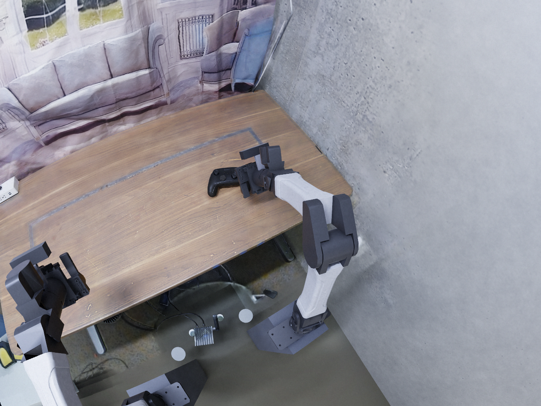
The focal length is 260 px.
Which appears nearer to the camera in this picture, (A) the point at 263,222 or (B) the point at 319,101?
(A) the point at 263,222

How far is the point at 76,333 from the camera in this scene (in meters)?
1.218

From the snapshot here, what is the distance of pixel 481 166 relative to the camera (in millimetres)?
533

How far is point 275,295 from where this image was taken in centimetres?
159.3

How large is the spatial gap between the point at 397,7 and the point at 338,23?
9.91 inches

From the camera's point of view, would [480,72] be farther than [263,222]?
No

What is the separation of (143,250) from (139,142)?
19.24 inches

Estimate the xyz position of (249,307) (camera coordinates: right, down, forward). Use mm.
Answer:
(-135, 661, 1552)

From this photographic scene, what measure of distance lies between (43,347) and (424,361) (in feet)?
4.514

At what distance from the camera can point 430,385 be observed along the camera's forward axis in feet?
2.972

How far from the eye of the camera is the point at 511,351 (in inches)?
20.06

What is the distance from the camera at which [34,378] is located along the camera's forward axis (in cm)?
19.4

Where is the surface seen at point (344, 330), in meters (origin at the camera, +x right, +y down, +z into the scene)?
(0.484, 0.834, 1.524)

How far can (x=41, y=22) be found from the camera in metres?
0.447

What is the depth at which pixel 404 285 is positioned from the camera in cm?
94.3

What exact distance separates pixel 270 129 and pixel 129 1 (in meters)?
0.795

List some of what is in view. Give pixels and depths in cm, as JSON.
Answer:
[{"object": "black controller", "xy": [218, 178], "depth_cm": 91.0}, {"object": "white box", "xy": [8, 187], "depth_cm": 71.2}]

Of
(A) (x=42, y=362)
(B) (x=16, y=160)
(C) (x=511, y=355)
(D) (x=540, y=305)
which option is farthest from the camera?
(B) (x=16, y=160)
